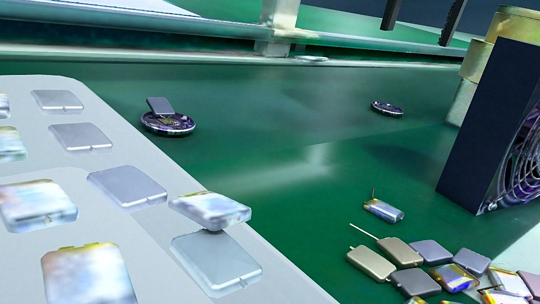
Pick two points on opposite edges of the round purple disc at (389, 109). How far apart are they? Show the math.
Real span ≈ 4.3 cm
Opposite edges: (370, 104), (403, 113)
Span in pixels = √((403 − 370)² + (113 − 104)²) = 34 px
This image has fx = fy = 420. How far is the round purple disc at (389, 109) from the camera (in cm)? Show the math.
Depth = focal length × real span / span in pixels = 420 × 4.3 / 34 = 53.1 cm
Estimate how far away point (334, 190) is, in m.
0.31
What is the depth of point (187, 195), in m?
0.14
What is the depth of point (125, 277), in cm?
9.8
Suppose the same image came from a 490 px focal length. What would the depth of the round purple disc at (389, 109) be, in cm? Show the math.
Depth = focal length × real span / span in pixels = 490 × 4.3 / 34 = 62.0 cm
